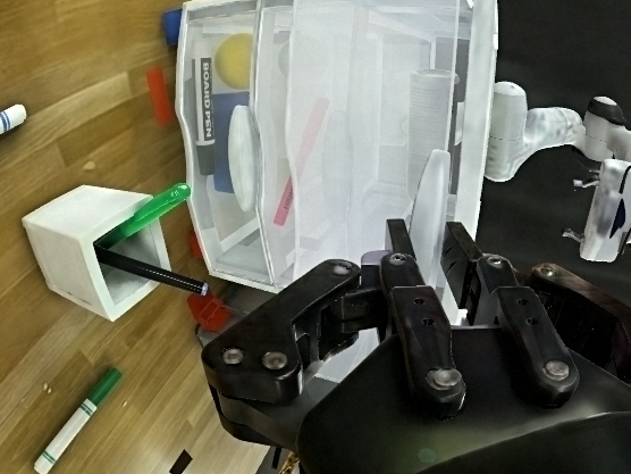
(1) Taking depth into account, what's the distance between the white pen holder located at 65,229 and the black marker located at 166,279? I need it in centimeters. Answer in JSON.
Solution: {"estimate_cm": 8}
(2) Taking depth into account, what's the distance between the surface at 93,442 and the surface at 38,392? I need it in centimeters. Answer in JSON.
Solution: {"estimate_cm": 10}
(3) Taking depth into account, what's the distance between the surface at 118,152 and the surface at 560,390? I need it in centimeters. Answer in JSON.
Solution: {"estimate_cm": 37}
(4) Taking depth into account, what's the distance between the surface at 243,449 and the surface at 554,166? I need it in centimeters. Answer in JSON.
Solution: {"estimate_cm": 122}
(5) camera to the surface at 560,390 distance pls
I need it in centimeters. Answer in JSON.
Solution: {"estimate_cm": 6}
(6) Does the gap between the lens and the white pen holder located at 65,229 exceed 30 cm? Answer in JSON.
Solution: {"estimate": false}
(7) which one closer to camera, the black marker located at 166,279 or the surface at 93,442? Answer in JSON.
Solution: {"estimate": "black marker located at 166,279"}
